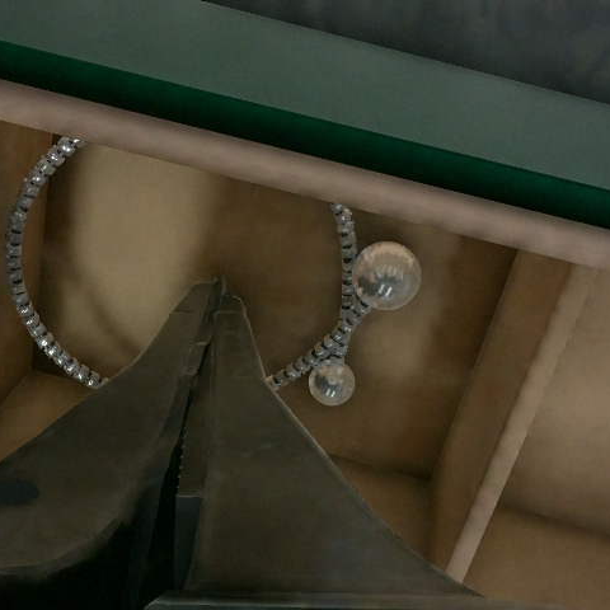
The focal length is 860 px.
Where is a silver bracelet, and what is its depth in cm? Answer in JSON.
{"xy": [381, 277], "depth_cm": 13.4}
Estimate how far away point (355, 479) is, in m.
0.156
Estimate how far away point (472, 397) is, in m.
0.143
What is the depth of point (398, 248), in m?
0.136
